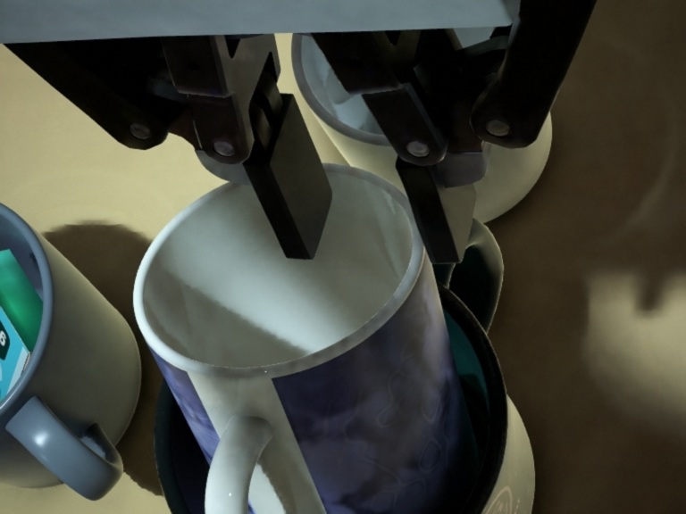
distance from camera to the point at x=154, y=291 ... 38cm.
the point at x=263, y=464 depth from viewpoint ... 37cm.
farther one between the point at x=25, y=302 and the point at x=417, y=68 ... The point at x=25, y=302.
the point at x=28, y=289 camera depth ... 48cm.
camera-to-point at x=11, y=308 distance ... 47cm.
